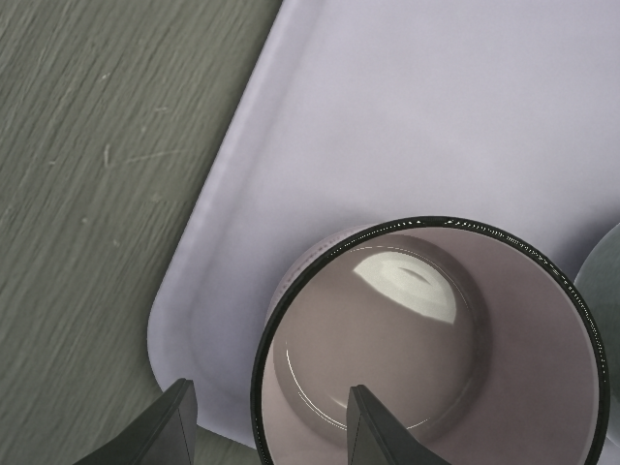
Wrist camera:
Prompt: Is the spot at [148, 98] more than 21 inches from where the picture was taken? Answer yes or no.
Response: No.

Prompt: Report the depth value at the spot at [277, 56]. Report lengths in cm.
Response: About 23.4 centimeters.

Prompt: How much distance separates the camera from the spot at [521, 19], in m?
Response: About 0.247 meters.

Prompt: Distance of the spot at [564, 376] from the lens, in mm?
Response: About 182 millimeters.

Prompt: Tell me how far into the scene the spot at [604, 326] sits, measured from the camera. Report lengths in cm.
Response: About 20.4 centimeters.

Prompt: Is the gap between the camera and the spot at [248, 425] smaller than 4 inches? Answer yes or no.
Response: No.

